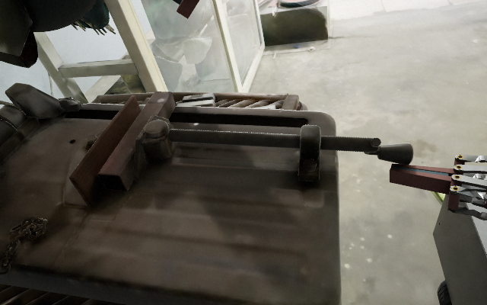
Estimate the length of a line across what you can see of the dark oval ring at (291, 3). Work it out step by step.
Real size: about 21.3 cm
Edge pixels: (277, 3), (313, 3)
Size in pixels = 313 - 277 = 36 px
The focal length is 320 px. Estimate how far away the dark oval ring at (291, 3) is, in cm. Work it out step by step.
Depth = focal length * real size / size in pixels = 320 * 21.3 / 36 = 189.3 cm
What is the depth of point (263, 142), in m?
0.374
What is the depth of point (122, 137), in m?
0.412
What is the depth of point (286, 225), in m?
0.322
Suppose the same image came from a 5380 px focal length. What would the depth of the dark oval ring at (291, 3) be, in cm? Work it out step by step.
Depth = focal length * real size / size in pixels = 5380 * 21.3 / 36 = 3183.2 cm
